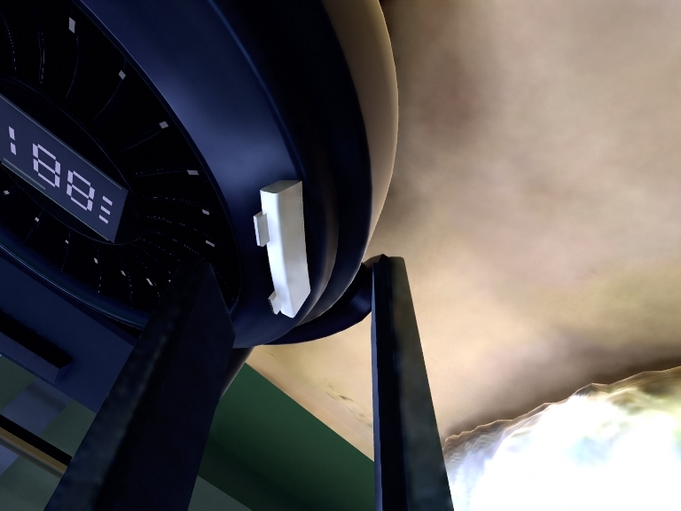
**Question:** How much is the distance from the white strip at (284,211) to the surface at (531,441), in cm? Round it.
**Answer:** Around 19 centimetres

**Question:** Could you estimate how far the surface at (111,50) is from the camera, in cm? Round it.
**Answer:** Around 10 centimetres

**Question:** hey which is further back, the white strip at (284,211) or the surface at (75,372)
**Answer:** The surface at (75,372)

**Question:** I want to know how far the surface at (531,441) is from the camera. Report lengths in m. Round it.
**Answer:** Around 0.20 metres

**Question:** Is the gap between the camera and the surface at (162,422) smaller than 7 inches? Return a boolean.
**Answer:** True

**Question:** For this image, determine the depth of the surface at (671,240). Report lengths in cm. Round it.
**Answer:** Around 15 centimetres

